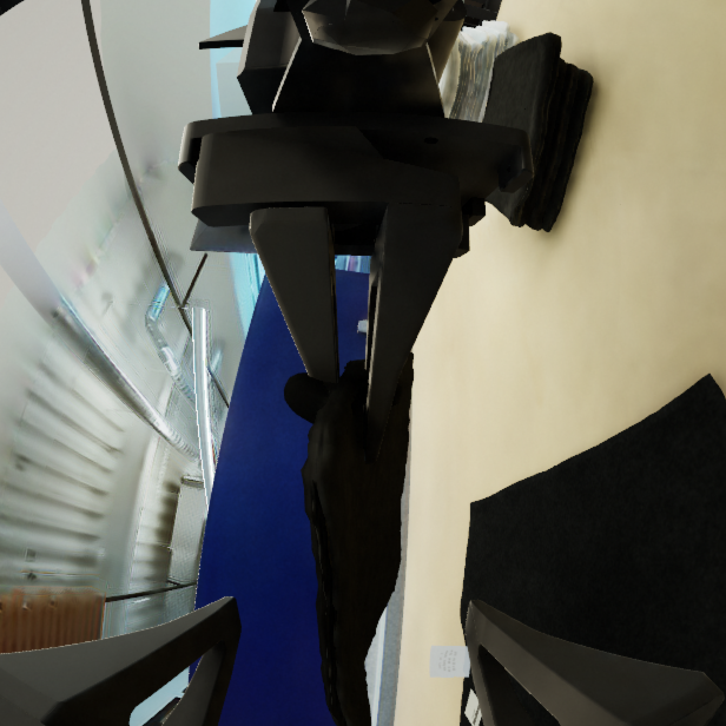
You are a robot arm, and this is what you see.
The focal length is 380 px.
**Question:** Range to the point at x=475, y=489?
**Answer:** about 15.9 in

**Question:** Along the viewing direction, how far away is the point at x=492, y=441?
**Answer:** about 15.0 in

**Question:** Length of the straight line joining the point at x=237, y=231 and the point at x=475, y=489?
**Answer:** about 60.1 in

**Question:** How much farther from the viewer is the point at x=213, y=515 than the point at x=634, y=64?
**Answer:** about 20.8 in

